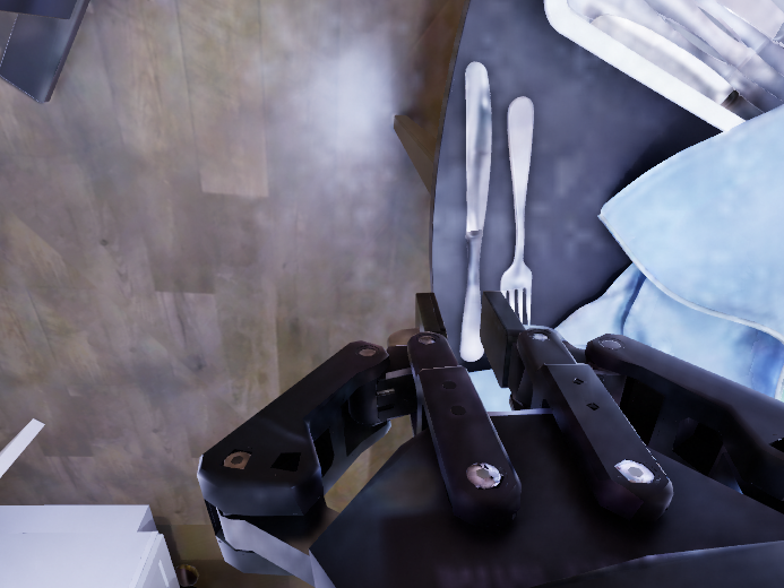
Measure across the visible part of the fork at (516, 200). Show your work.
Actual size: about 13.3 cm
Opposite edges: (515, 289), (518, 97)
Size in the image = sqrt((518 - 515)^2 + (289 - 97)^2) = 192 px
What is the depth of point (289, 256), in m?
1.076
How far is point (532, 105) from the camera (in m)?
0.266
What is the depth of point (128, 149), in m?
0.917
